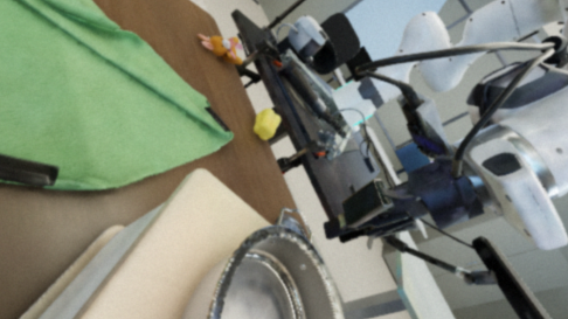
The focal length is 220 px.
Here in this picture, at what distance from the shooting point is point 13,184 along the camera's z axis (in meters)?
0.174

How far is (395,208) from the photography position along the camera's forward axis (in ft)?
0.747

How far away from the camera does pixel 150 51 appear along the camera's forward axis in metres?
0.300

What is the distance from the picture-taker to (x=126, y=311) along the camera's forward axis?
3.61 inches

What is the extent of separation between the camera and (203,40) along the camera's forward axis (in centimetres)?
42.7

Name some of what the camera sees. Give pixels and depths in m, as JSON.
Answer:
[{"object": "black cylinder", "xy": [304, 91], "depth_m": 0.558}, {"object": "yellow bell pepper", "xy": [271, 123], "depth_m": 0.428}]

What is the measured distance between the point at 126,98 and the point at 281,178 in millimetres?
262

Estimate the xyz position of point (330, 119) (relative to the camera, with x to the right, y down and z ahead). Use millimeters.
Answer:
(141, -114, 596)

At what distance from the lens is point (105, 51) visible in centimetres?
25.9

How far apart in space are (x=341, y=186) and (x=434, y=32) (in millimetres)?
510

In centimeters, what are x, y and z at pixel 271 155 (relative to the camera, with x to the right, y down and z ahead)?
(-1.5, -0.9, 44.6)

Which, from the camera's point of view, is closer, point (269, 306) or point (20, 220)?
point (269, 306)

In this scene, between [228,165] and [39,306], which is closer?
[39,306]

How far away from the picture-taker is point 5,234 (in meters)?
0.162

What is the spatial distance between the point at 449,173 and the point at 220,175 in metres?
0.278

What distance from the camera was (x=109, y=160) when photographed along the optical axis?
221 millimetres

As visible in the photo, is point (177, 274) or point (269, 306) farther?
point (269, 306)

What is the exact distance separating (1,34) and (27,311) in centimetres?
20.8
